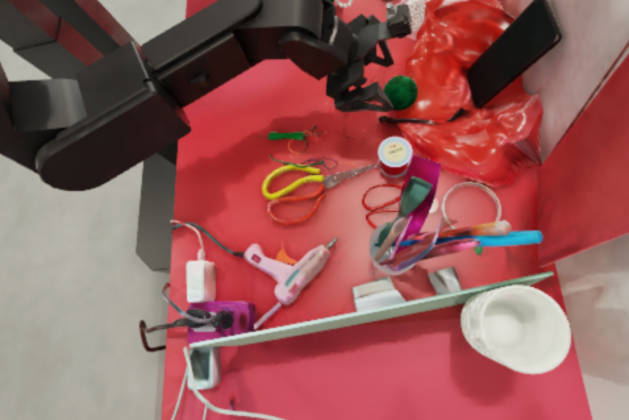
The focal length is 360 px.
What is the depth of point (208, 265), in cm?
56.5
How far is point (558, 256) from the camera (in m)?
0.433
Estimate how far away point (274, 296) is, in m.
0.569
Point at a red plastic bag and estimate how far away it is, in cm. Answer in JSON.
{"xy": [507, 140], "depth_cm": 54.1}
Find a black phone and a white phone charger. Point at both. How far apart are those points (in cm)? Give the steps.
Black phone: pixel (524, 49), depth ≈ 50.7 cm
White phone charger: pixel (198, 271), depth ≈ 55.0 cm
Gap across the image ≈ 56.6 cm
Depth gap = 55.0 - 50.7 = 4.3 cm
Total distance = sqrt(gap across the image^2 + depth gap^2) = sqrt(56.6^2 + 4.3^2) = 56.8 cm
